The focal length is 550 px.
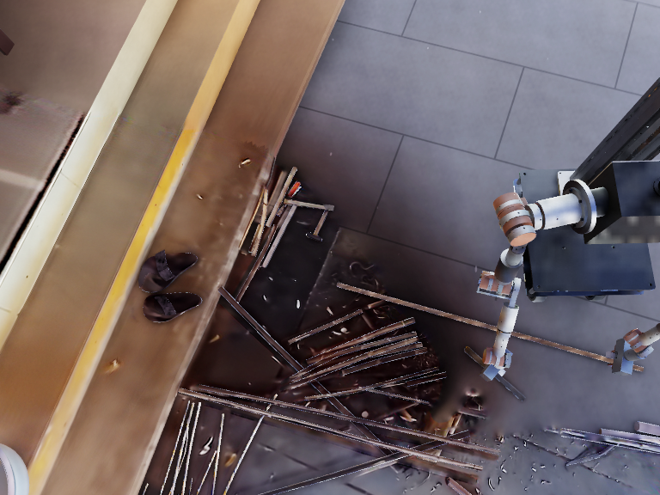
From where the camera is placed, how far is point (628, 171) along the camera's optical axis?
65.41 inches

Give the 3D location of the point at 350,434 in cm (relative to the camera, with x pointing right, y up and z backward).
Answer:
(8.7, -80.2, -234.2)

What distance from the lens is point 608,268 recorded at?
2156 millimetres

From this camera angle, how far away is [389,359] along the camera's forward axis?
8.040 feet

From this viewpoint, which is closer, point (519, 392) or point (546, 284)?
point (546, 284)

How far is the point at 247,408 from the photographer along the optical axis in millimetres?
2406

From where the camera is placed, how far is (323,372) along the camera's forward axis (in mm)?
2415

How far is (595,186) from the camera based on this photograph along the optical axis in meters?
1.793

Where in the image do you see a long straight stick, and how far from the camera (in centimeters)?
(255,326), 250.9 centimeters

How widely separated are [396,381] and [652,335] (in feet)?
3.346

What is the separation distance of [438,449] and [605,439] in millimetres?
692

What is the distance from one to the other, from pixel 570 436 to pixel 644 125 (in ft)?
4.407

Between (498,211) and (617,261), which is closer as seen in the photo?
(498,211)

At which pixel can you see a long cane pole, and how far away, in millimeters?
[350,436], 2336 millimeters

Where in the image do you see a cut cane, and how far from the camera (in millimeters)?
(370, 336), 2480 millimeters

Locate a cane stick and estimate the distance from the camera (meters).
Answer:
(483, 326), 2.478 meters

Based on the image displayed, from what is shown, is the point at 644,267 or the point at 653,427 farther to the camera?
the point at 653,427

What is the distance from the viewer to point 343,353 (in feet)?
8.021

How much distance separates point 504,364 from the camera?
6.891ft

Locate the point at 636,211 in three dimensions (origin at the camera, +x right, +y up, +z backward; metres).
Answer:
(0.911, 0.106, -1.623)

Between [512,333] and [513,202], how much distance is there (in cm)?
95.0
